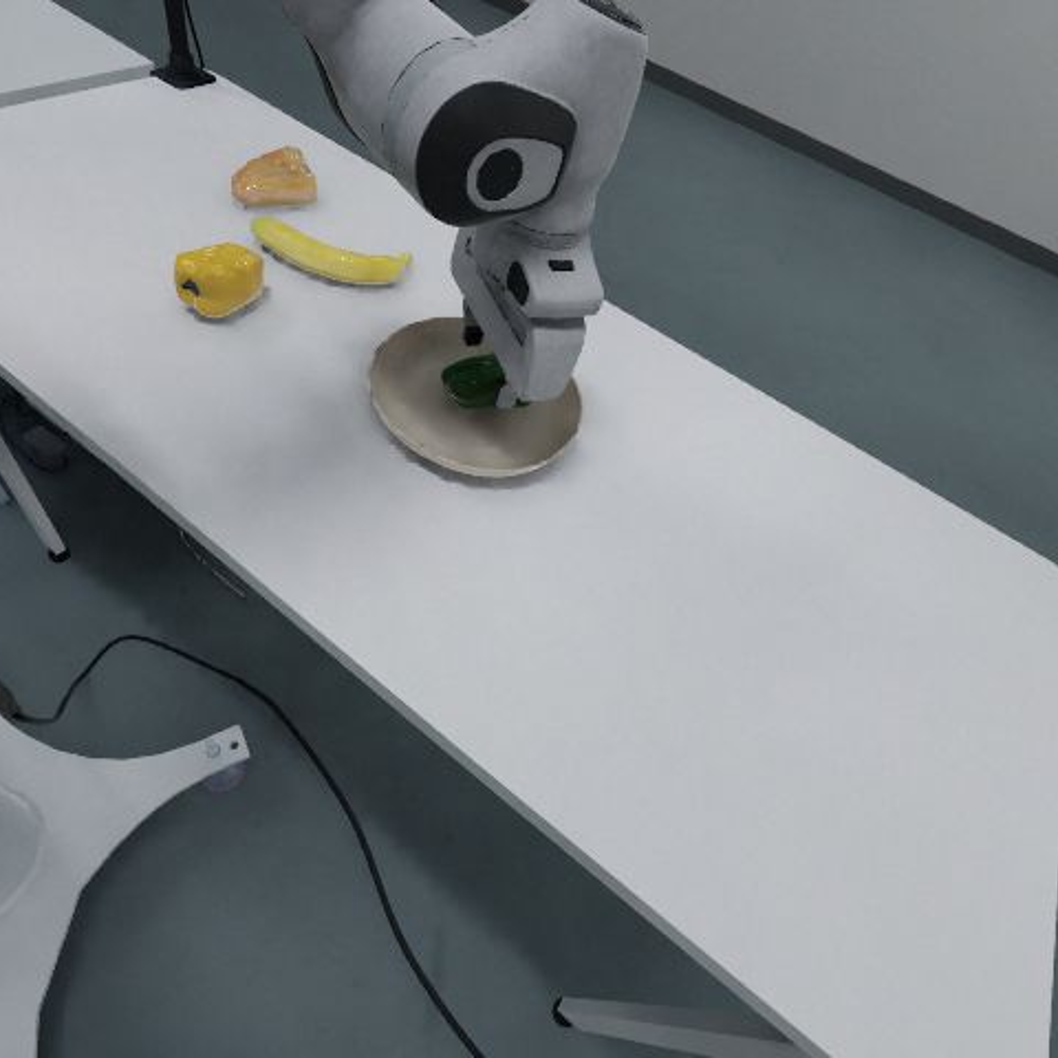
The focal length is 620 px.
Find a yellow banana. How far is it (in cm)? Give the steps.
Location: (327, 263)
Endpoints: (255, 237), (402, 273)
Apparent span = sqrt((402 - 255)^2 + (273 - 237)^2) = 151 px
Physical span: about 17.8 cm
Distance from the camera = focal length * physical span / apparent span = 620 * 17.8 / 151 = 73.1 cm
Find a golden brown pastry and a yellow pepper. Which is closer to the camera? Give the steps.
Golden brown pastry: pixel (265, 184), depth: about 79.4 cm
Yellow pepper: pixel (212, 285), depth: about 62.9 cm
Compare the depths: 62.9 < 79.4
Answer: yellow pepper
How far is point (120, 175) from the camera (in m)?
0.790
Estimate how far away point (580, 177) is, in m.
0.436
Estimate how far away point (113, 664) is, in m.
1.220
